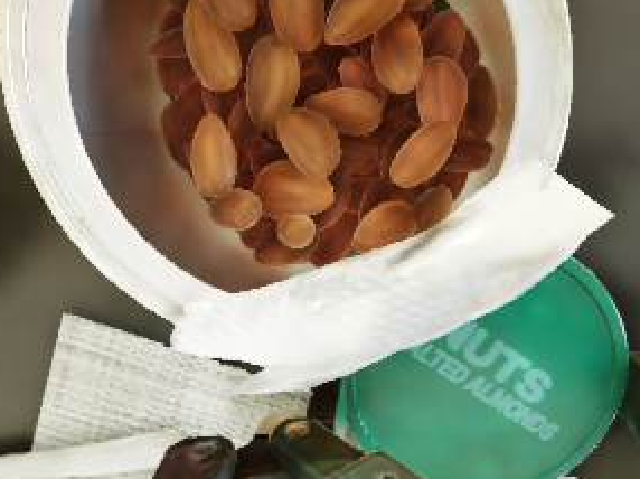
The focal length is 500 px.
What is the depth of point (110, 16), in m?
0.095
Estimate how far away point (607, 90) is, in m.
0.136
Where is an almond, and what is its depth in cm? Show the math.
Pixel: (262, 97)
Edge pixels: (246, 82), (299, 82)
Span in pixels = 299 - 246 = 53 px
Real span ≈ 1.1 cm
Distance from the camera = focal length · real span / span in pixels = 500 · 1.1 / 53 = 10.4 cm
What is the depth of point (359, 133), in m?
0.107
